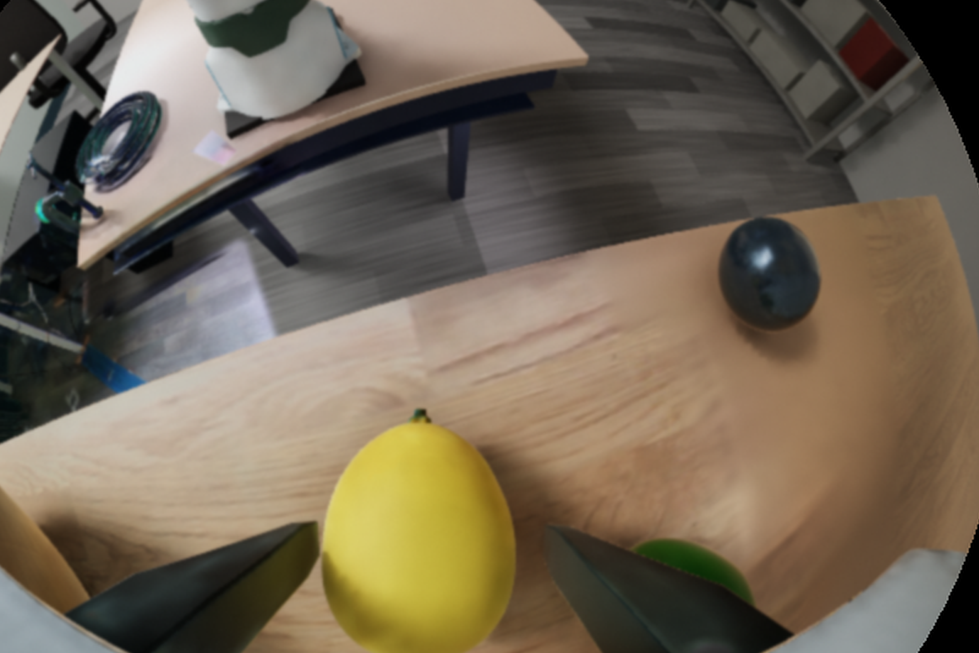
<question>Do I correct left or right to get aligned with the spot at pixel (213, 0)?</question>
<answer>left</answer>
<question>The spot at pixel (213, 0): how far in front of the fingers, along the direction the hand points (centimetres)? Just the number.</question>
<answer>0.9</answer>
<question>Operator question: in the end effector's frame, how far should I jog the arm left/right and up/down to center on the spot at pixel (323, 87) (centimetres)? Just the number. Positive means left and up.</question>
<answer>12.9, 39.1</answer>
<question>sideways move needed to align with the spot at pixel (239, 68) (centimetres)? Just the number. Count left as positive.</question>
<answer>20.4</answer>
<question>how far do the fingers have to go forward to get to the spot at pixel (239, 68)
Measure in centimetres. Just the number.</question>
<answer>9.9</answer>
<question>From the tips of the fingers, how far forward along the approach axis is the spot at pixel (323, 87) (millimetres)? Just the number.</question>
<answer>163</answer>
